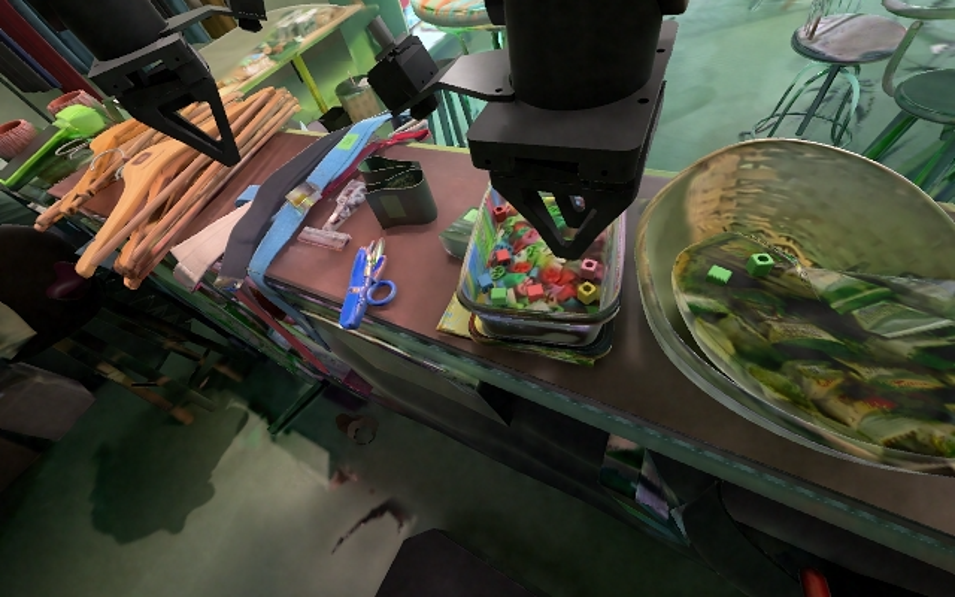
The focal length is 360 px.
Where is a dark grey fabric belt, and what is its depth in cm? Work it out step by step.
Pixel: (260, 211)
Endpoints: (214, 286), (320, 137)
Apparent size = sqrt((320 - 214)**2 + (286 - 137)**2) = 183 px
Real size ~ 26.5 cm
Depth = focal length * real size / apparent size = 360 * 26.5 / 183 = 52.1 cm
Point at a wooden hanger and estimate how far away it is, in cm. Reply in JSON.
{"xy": [152, 163], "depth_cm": 57.2}
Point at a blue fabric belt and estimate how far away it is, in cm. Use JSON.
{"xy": [357, 141], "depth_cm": 53.4}
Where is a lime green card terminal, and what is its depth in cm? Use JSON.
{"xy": [58, 132], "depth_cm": 75.9}
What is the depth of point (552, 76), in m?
0.128
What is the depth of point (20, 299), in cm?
101.3
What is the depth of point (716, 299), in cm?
23.3
